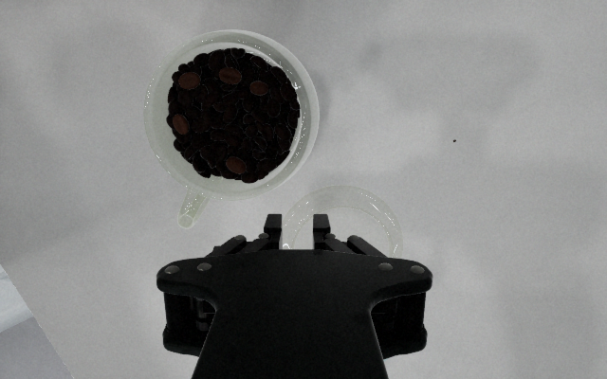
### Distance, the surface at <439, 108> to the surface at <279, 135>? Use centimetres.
About 12.5 cm, straight-line.

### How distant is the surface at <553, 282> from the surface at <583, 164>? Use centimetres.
Around 9.3 cm, point to point.

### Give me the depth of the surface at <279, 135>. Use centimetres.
The surface at <279, 135> sits about 21.8 cm away.

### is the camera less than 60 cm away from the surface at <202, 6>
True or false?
true

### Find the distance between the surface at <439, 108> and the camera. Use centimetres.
About 27.6 cm.

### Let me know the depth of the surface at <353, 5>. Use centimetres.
26.0 cm from the camera.

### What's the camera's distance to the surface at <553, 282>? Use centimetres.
It's 30.7 cm away.

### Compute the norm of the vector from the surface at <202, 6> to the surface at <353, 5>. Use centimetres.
Just about 9.8 cm.

